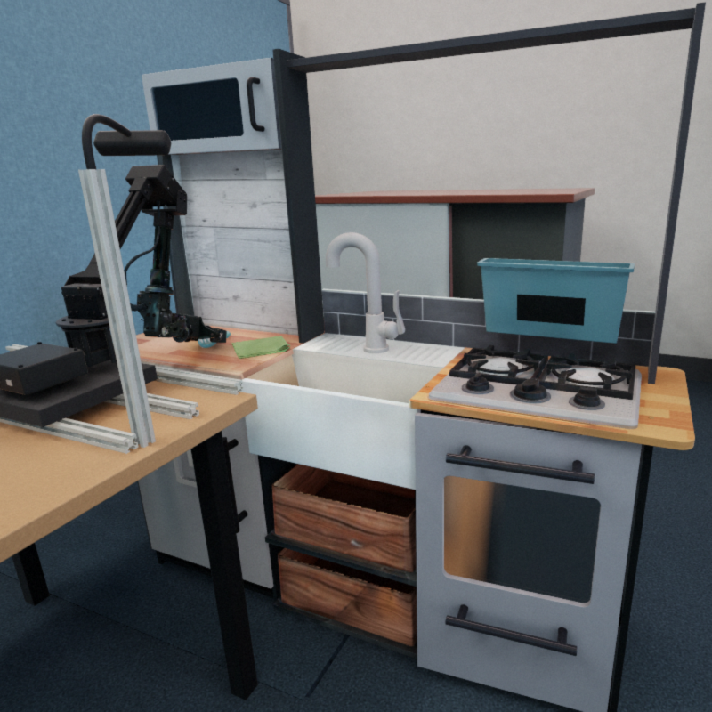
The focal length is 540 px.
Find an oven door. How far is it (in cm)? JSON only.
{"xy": [521, 519], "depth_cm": 84.2}
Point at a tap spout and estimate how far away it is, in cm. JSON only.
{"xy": [376, 286], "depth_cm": 104.9}
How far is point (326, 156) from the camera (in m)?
2.793
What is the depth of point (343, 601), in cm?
107.9
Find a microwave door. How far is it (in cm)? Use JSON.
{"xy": [230, 109], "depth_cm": 106.3}
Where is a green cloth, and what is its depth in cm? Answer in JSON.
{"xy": [247, 350], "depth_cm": 110.5}
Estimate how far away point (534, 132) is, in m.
2.359
